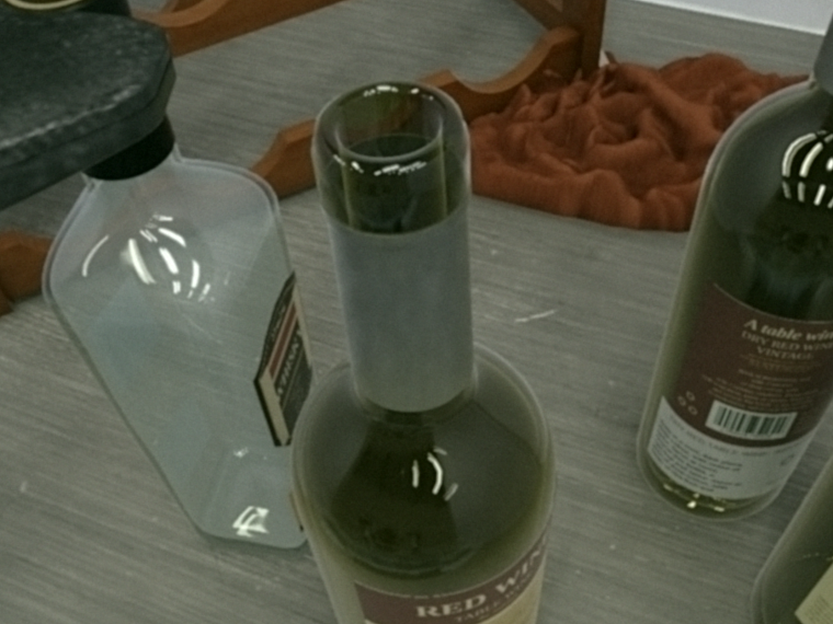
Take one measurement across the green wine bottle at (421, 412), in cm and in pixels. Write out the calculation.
Physical span ≈ 6.5 cm
Endpoints: (290, 449), (528, 382)
Apparent span = √((528 - 290)² + (449 - 382)²) = 247 px
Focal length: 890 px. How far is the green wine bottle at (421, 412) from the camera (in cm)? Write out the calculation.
Distance from the camera = focal length · physical span / apparent span = 890 · 6.5 / 247 = 23.4 cm
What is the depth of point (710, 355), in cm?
33.6
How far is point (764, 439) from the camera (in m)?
0.361
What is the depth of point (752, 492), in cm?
39.9
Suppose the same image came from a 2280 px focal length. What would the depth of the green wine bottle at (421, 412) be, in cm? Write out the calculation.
Distance from the camera = focal length · physical span / apparent span = 2280 · 6.5 / 247 = 60.0 cm
